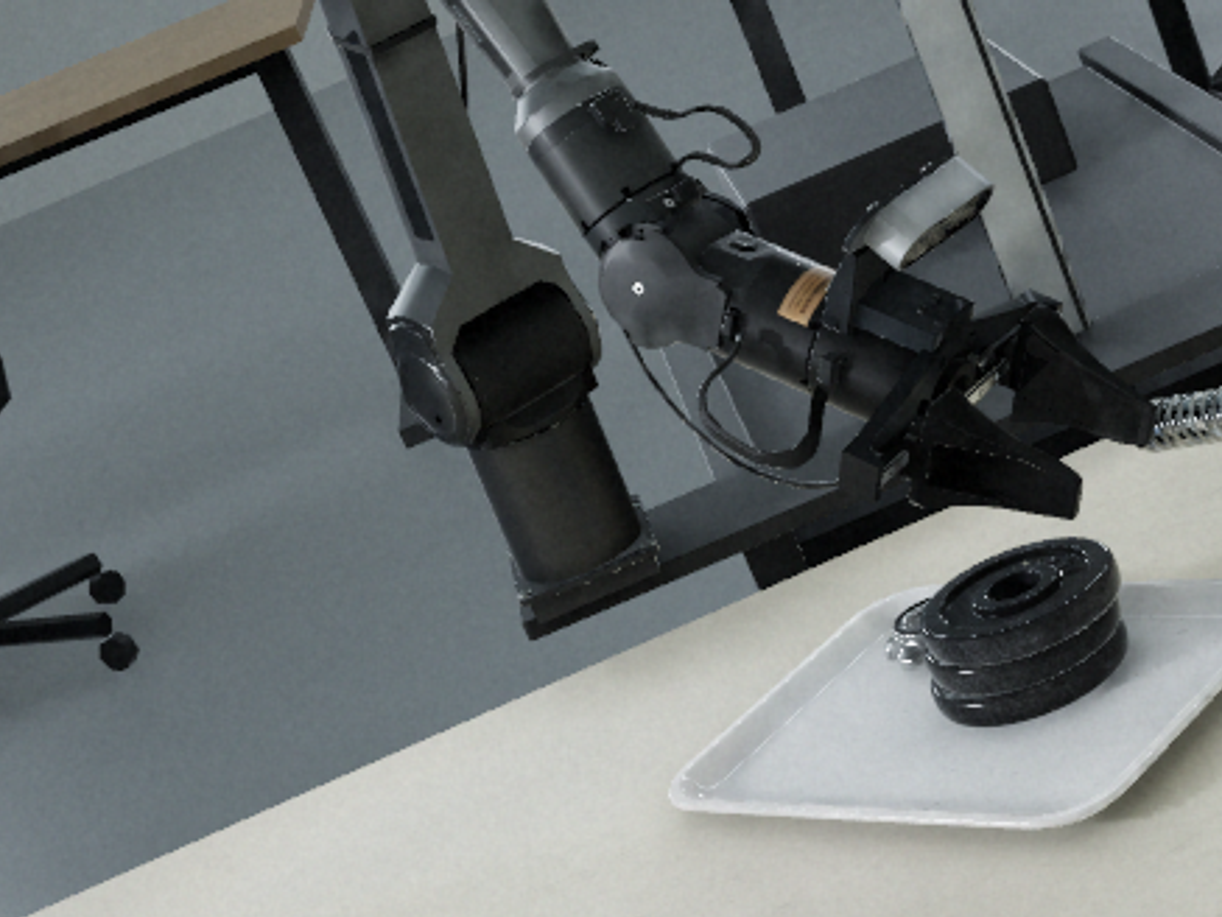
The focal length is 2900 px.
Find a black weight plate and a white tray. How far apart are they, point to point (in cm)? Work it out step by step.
Black weight plate: pixel (999, 610), depth ≈ 130.1 cm
White tray: pixel (815, 725), depth ≈ 137.7 cm
Offset in the image plane ≈ 10.2 cm
Depth offset = 137.7 − 130.1 = 7.6 cm
Distance = √(offset in the image plane² + depth offset²) = √(10.2² + 7.6²) = 12.7 cm
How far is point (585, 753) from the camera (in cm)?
146.3
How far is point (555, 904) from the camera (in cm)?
131.8
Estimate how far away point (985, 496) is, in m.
1.267
